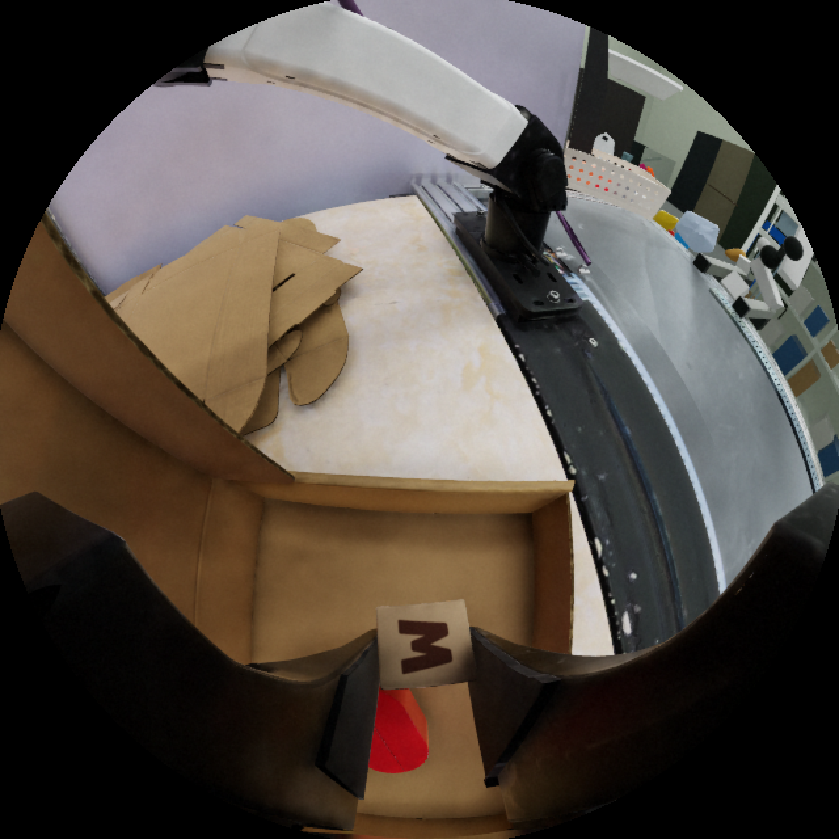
Is the gripper more to the left than the flat brown cardboard sheet seen at 324,283 is? Reply YES or NO.
Answer:
NO.
Along the approach direction, how far must the gripper still advance to reach the flat brown cardboard sheet seen at 324,283?
Answer:
193 mm.
Am I supposed to move up or down in my camera frame to point at the flat brown cardboard sheet seen at 324,283?
Answer:
Up.
